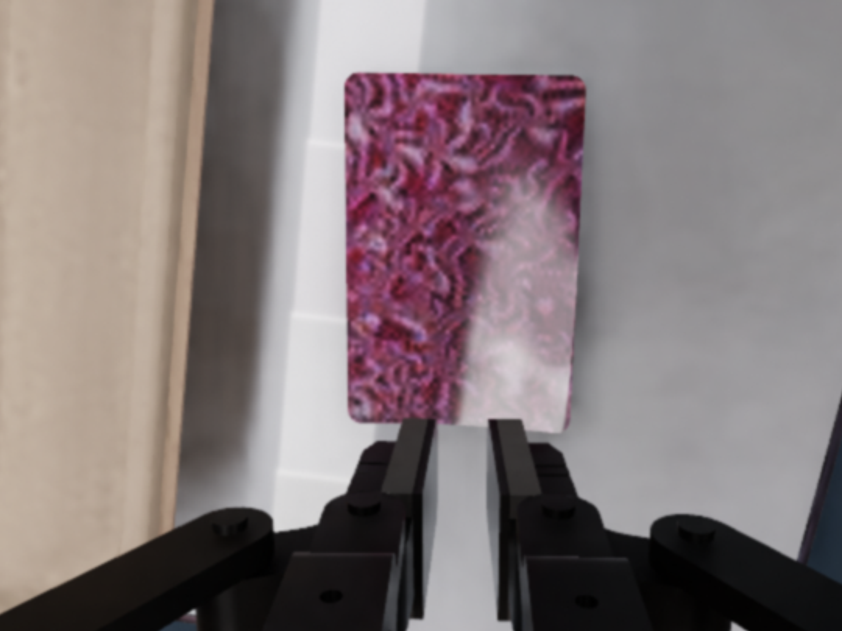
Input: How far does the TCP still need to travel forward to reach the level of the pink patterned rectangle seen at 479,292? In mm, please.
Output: 48 mm along the approach axis.
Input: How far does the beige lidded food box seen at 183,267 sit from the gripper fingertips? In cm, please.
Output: The fingertips are 6.9 cm from the beige lidded food box seen at 183,267.
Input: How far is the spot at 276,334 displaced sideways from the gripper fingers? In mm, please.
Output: For the spot at 276,334: 48 mm to the left.
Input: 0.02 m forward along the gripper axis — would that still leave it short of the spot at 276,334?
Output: yes
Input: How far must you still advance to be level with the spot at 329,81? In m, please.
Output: Approximately 0.050 m.
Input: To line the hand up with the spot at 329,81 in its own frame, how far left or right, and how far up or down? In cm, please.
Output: The alignment correction needed for the spot at 329,81 in the gripper's own frame is 3.3 cm to the left and 7.9 cm up.
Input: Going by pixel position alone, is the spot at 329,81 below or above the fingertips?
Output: The spot at 329,81 appears above the fingertips in the camera image.
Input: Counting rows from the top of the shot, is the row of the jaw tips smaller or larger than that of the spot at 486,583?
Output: The row number is smaller for the jaw tips.
